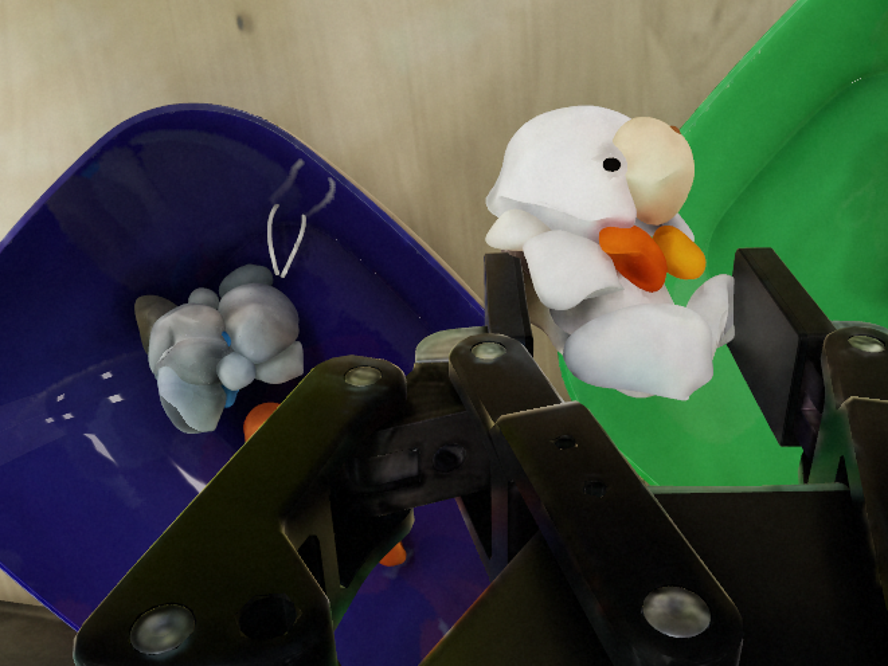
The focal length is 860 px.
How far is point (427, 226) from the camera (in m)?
0.332
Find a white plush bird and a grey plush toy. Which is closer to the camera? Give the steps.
White plush bird: at (625, 326), depth ≈ 14.5 cm
Grey plush toy: at (182, 349), depth ≈ 30.6 cm
Depths: 14.5 < 30.6
Closer: white plush bird
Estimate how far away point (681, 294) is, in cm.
31.7
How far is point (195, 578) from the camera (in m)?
0.087
